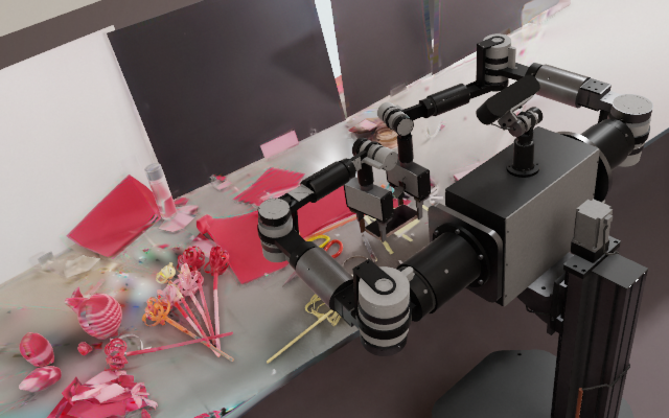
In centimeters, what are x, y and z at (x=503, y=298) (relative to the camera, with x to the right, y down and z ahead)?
(37.2, 19.7, 146.0)

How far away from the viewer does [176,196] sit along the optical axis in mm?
2371

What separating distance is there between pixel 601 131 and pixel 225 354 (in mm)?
1105

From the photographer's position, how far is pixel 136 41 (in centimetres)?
214.8

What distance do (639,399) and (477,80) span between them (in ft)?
4.248

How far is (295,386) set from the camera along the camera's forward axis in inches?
101.36

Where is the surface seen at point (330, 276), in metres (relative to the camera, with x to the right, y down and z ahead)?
(-0.008, 0.145, 1.430)

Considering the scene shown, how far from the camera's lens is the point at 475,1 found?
9.109 ft

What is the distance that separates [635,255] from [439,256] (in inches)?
74.66

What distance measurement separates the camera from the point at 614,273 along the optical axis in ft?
4.509

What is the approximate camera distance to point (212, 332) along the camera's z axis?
1795 mm

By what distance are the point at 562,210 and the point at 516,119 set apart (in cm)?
26.4

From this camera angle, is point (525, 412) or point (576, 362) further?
point (525, 412)

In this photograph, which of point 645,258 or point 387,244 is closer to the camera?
point 387,244

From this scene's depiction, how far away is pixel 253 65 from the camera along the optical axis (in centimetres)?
238.5

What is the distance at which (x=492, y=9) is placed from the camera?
9.511 ft

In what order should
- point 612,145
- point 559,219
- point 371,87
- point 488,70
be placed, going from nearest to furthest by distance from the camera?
point 559,219
point 612,145
point 488,70
point 371,87
